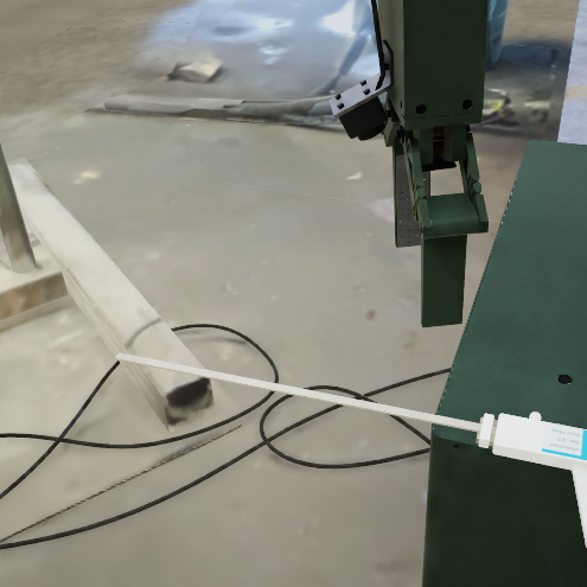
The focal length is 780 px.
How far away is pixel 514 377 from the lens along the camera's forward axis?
0.681 m

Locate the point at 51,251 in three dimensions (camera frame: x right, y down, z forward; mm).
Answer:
(-430, -74, 1390)

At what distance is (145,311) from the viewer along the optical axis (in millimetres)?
1216

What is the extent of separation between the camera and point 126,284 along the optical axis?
1.279m

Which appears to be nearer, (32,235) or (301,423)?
(301,423)

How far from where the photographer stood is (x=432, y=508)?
68.5cm

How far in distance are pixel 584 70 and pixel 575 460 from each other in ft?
4.084

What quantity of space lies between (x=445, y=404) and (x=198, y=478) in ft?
1.534

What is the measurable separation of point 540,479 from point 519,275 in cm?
25.2

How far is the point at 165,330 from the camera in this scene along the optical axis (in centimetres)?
117.5

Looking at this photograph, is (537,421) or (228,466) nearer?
(537,421)

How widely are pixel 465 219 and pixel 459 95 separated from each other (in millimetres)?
62

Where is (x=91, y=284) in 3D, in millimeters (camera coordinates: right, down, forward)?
(-331, -16, 1284)

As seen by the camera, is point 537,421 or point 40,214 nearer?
point 537,421

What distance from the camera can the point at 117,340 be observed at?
1175 mm

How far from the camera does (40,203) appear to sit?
1515mm

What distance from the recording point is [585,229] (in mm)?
865
